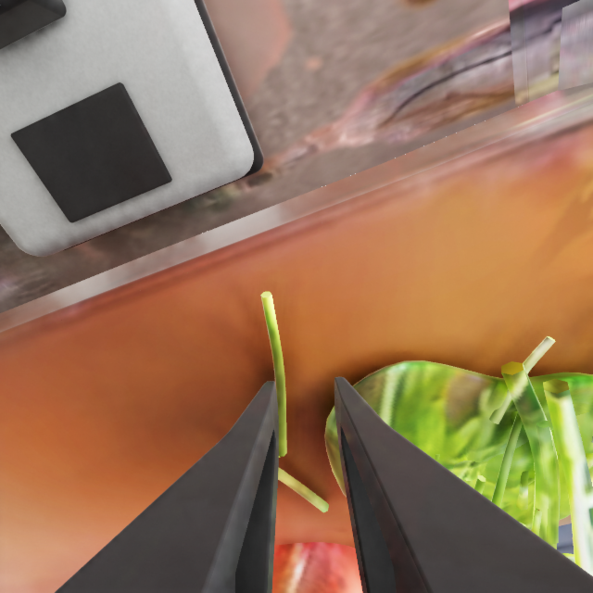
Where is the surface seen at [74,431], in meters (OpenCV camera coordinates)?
(-0.087, 0.053, 0.133)

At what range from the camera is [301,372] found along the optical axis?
0.123 meters

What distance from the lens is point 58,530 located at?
6.34 inches

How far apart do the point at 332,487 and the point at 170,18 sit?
599 mm

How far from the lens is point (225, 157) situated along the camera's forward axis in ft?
1.801

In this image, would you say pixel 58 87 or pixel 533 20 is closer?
pixel 533 20

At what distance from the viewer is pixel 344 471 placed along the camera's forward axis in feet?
0.317

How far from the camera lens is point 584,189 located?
0.096 meters

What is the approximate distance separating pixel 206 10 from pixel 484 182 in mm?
658

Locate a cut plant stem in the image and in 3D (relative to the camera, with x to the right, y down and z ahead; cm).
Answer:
(279, 359), at (-0.6, 2.1, 11.3)

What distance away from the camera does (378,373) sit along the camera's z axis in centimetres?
11.4

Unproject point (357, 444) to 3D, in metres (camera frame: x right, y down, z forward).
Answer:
(0.013, 0.032, 0.072)

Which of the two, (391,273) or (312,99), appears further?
(312,99)

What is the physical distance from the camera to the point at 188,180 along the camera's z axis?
56.5 cm

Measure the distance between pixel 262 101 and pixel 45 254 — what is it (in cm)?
51.6

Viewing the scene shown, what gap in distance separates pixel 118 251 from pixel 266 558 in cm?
87.4

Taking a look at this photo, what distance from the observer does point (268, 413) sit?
0.284 ft

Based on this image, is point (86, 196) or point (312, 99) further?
point (312, 99)
